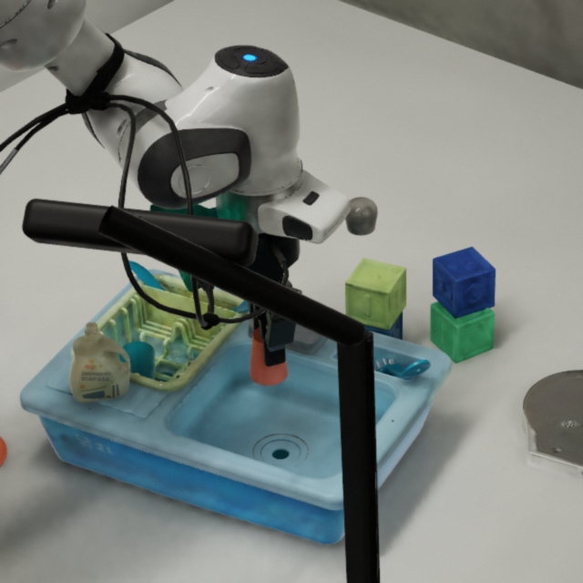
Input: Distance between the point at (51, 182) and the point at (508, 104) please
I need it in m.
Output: 0.65
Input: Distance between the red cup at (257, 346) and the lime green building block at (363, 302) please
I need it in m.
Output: 0.21
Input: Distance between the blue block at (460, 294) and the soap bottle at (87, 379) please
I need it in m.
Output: 0.45
